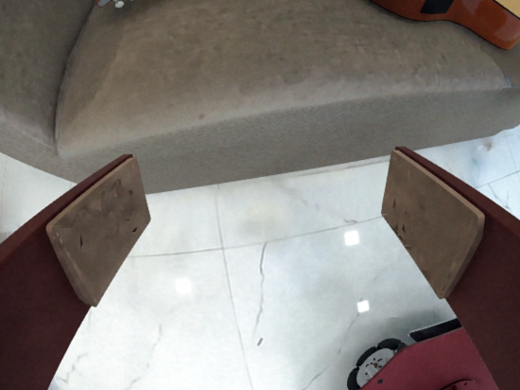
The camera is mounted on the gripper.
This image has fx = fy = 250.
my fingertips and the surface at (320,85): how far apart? 12.3 in
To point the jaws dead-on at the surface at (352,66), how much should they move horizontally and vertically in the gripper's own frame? 5.2 in right and 1.9 in up
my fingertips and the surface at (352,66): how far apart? 13.5 in
